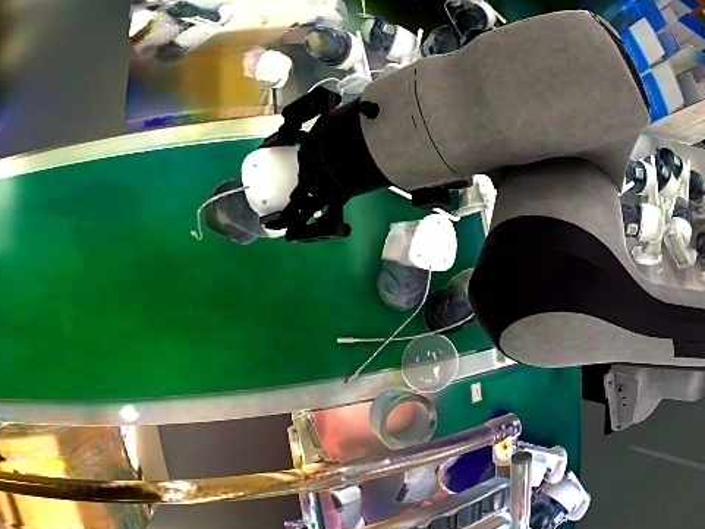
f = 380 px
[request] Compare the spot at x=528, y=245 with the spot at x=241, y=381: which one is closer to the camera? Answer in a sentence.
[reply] The spot at x=528, y=245 is closer to the camera.
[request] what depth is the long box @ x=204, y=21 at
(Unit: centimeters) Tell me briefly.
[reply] 64.5 cm or so.
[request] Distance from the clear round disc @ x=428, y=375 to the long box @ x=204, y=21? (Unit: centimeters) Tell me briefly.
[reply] 82.3 cm
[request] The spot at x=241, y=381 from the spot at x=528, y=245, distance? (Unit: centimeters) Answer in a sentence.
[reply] It's about 52.0 cm.
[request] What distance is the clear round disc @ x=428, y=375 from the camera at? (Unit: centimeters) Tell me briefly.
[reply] Maybe 60.6 cm.
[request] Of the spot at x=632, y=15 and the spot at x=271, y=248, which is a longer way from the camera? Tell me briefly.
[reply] The spot at x=632, y=15.
